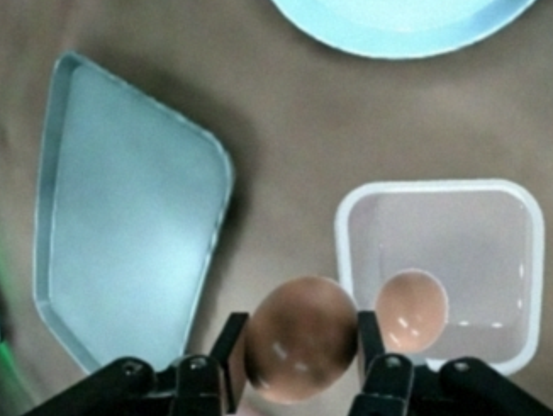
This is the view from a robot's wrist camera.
Who's closer to the camera, the spot at pixel (212, 197) or the egg at (302, 350)?
Answer:
The nearer to the camera, of the spot at pixel (212, 197) and the egg at (302, 350), is the egg at (302, 350).
Tell me the distance from the viewpoint to the tray at (94, 265).
Answer:
From where the picture was taken, the tray at (94, 265) is about 431 millimeters away.
What depth does the camera see the spot at pixel (292, 28) at?
Answer:
The spot at pixel (292, 28) has a depth from the camera of 259 millimeters.
distance camera the spot at pixel (397, 140)
Answer:
The camera depth at the spot at pixel (397, 140) is 239 millimeters.
Estimate how far from the lens the spot at pixel (219, 311) is.
Answer:
The distance between the camera and the spot at pixel (219, 311) comes out to 344 millimeters.
Please tell me the depth of the spot at pixel (231, 12) as seen from the camera.
Answer:
In this image, the depth of the spot at pixel (231, 12) is roughly 281 millimeters.
Between the spot at pixel (224, 236) and the spot at pixel (87, 323), which is at greater depth?
Answer:
In this photo, of the spot at pixel (224, 236) and the spot at pixel (87, 323), the more distant one is the spot at pixel (87, 323).
